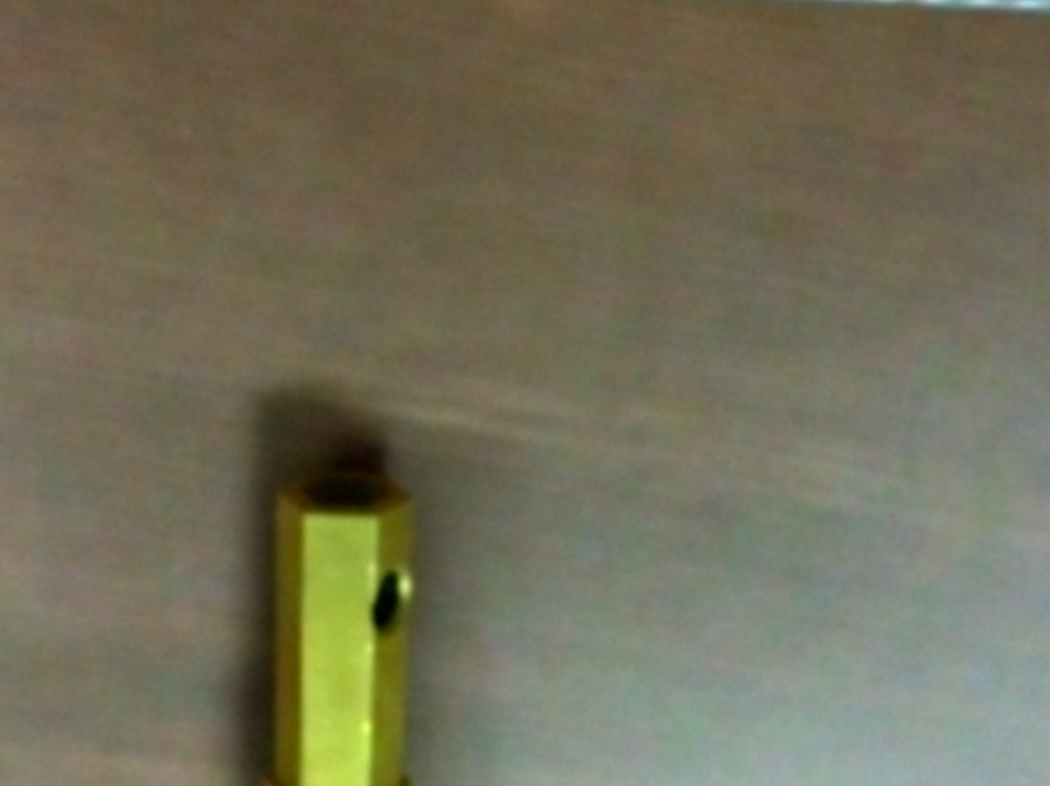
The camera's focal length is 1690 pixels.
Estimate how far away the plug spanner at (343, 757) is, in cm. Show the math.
Physical size ≈ 1.8 cm
Edge pixels: (276, 757), (400, 757)
Size in the image = 400 - 276 = 124 px
Distance from the camera = focal length * physical size / size in the image = 1690 * 1.8 / 124 = 24.5 cm
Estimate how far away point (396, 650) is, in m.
0.23
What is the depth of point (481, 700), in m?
0.25
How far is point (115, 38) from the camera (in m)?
0.21
